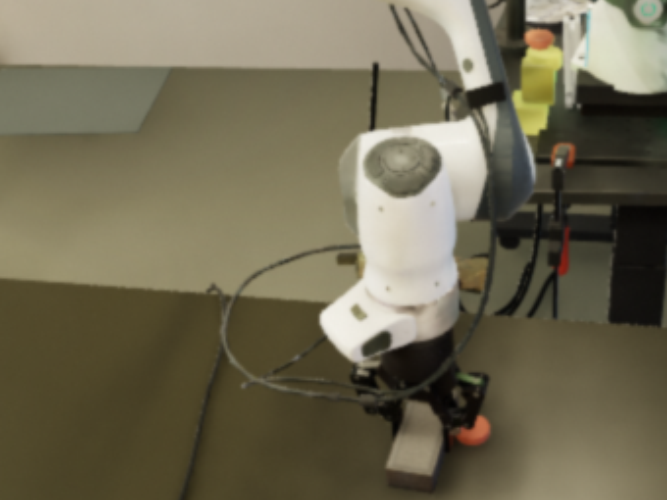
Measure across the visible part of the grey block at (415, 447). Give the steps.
Physical size ≈ 5.5 cm
Endpoints: (394, 441), (445, 456)
Size in the image = √((445 - 394)² + (456 - 441)²) = 53 px
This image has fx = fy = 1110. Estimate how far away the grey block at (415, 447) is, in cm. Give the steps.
Distance = focal length · physical size / size in the image = 1110 · 5.5 / 53 = 115.2 cm
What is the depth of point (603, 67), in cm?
142.8
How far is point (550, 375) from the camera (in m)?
1.254
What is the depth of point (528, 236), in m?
2.518
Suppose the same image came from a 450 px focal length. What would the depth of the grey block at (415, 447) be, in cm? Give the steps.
Distance = focal length · physical size / size in the image = 450 · 5.5 / 53 = 46.7 cm
